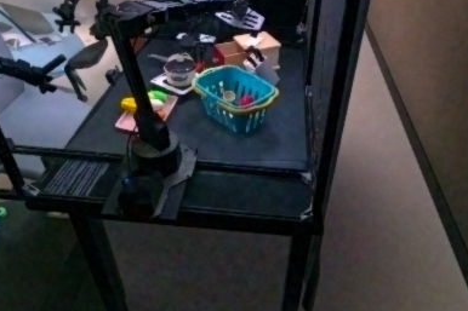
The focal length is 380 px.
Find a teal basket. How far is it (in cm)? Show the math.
Location: (216, 75)
Opposite edges: (197, 75), (265, 115)
Span in the image = √((265 - 197)² + (115 - 75)²) = 79 px
True span ≈ 26.1 cm
Distance from the camera = focal length · true span / span in the image = 380 · 26.1 / 79 = 125.5 cm
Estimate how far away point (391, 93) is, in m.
2.852
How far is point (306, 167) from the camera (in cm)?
110.0
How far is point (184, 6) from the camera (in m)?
0.881
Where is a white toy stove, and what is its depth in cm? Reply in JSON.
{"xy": [176, 91], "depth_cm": 136.2}
